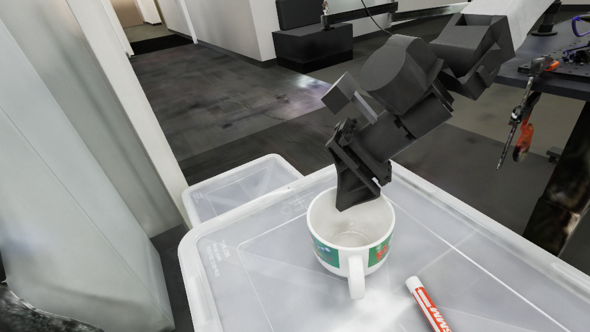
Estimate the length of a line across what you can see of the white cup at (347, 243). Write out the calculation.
Physical span ≈ 10.5 cm
Endpoints: (310, 237), (389, 250)
Span in the image = √((389 − 310)² + (250 − 237)²) = 80 px
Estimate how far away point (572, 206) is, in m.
0.631
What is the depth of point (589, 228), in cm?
111.8
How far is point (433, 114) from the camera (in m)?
0.316
